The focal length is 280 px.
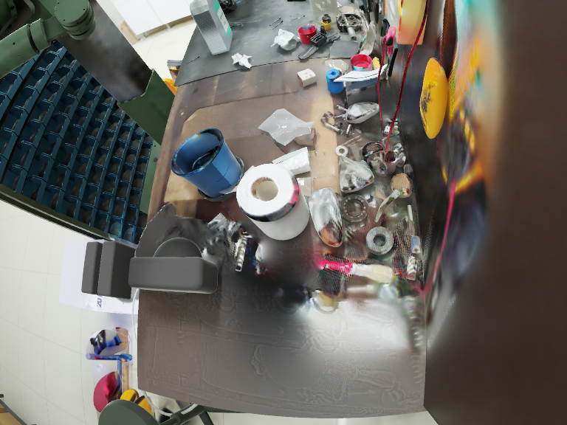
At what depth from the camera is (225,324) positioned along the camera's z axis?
497 mm

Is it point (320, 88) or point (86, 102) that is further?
point (86, 102)

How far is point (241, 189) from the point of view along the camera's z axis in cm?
45.0

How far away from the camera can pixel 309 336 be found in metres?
0.457

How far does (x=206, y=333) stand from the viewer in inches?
19.59

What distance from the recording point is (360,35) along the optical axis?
67.1 cm

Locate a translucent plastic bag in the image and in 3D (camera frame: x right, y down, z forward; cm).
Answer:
(286, 128), at (0.6, -18.1, 58.9)

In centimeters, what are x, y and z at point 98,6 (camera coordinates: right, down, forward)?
(-56.0, -62.5, 55.5)

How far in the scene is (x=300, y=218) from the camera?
0.473m

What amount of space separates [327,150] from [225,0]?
0.744m

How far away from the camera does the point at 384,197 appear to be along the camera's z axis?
511 mm

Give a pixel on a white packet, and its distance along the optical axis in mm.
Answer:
(300, 161), 547 mm

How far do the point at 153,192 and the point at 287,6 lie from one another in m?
0.764

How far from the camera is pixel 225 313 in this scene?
19.84 inches

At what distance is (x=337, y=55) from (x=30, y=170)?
1.275m

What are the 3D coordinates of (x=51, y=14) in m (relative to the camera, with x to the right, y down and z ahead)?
(-0.561, -0.479, 0.388)

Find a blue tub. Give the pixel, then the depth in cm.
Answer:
(189, 161), 56.4 cm

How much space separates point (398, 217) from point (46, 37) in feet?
2.587

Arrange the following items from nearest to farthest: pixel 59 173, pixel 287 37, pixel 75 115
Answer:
pixel 287 37 < pixel 59 173 < pixel 75 115

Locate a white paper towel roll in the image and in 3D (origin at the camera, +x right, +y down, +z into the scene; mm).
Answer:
(272,196), at (-19, -28, 501)

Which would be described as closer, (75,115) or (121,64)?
(121,64)

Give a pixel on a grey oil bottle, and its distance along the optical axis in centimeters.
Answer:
(215, 21), 65.6 centimeters
